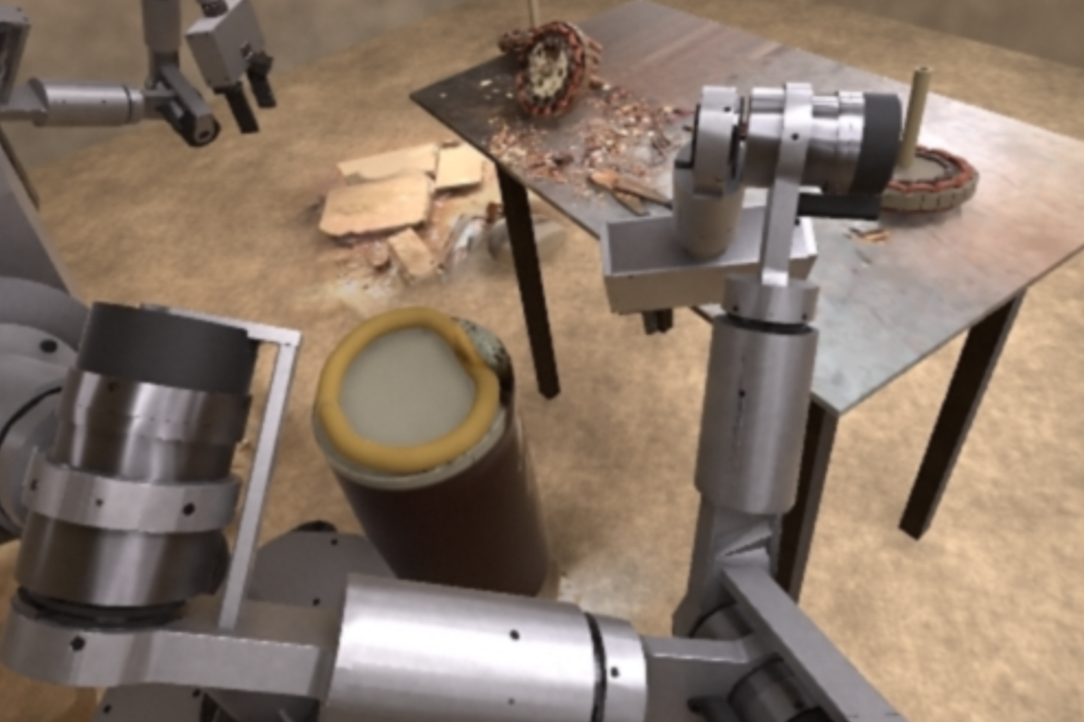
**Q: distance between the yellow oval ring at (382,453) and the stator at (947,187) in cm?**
82.1 cm

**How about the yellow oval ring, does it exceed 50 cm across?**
no

